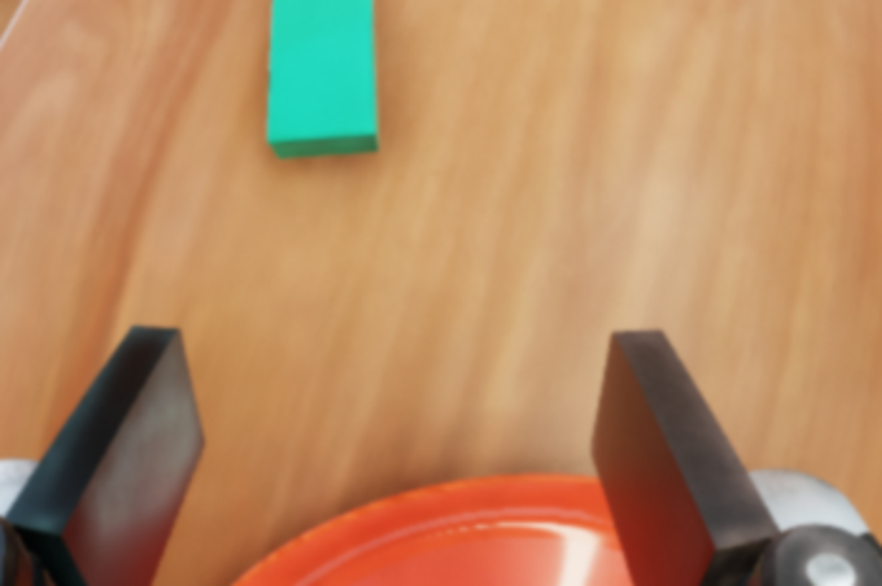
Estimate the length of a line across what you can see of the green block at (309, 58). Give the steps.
True span ≈ 3.0 cm
Edge pixels: (270, 58), (375, 58)
Apparent span = 375 - 270 = 105 px
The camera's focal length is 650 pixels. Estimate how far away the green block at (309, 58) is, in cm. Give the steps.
Distance = focal length × true span / apparent span = 650 × 3.0 / 105 = 18.6 cm
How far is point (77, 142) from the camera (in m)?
0.184
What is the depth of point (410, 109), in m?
0.185
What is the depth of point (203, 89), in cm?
18.8
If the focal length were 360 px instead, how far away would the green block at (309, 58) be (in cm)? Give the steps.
Distance = focal length × true span / apparent span = 360 × 3.0 / 105 = 10.3 cm
